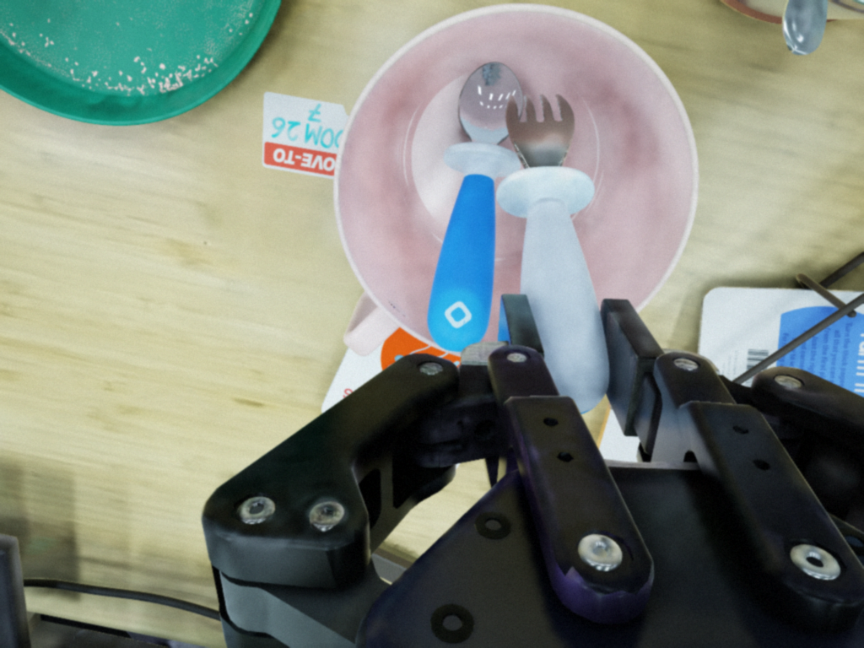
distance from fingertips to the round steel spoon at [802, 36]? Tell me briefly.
Around 3.9 inches to the round steel spoon at [802, 36].
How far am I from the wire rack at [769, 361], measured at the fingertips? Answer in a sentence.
That's about 5.9 inches.
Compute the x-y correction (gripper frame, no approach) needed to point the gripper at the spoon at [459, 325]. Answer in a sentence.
The alignment correction needed for the spoon at [459, 325] in the tool frame is 1.1 inches left and 0.8 inches down.
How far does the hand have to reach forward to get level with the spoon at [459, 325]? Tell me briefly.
1.7 inches ahead.
